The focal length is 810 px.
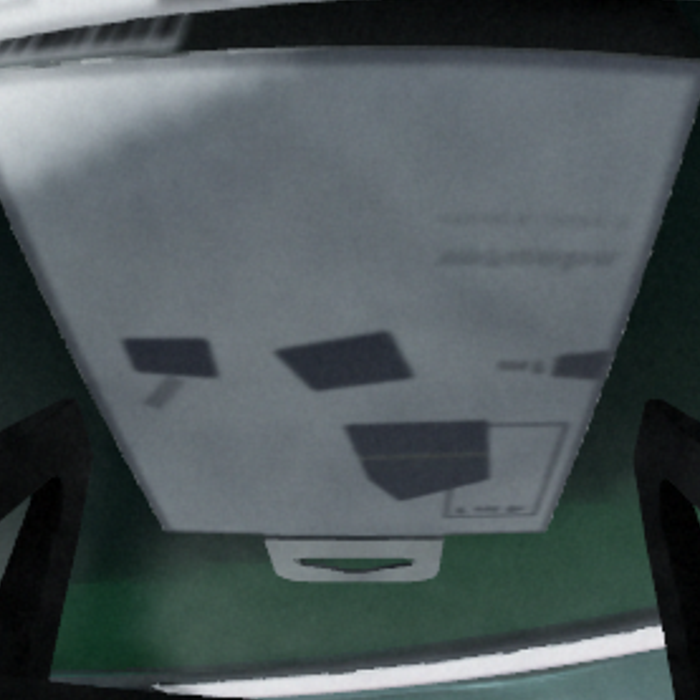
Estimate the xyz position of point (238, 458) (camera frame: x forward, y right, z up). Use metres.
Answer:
(0.164, -0.023, -0.022)

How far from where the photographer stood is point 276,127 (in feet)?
0.320

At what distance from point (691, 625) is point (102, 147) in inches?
4.33

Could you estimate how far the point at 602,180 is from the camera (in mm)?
103

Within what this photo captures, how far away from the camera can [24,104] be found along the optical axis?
0.094m

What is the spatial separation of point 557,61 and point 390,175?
0.087ft

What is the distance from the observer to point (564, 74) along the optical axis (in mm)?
90

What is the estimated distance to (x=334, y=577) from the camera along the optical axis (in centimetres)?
21.5

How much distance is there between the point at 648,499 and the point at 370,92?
83 mm

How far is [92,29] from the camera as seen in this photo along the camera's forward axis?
0.094 meters

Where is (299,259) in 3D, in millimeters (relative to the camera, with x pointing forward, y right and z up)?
(117, -7, 13)

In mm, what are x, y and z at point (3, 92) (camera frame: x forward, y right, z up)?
(93, -44, 32)

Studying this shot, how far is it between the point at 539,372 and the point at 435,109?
0.059 m

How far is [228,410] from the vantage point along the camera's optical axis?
0.150m

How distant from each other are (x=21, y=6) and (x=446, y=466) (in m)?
0.119

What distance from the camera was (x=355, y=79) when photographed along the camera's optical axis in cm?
9.2

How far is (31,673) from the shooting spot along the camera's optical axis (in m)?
0.115
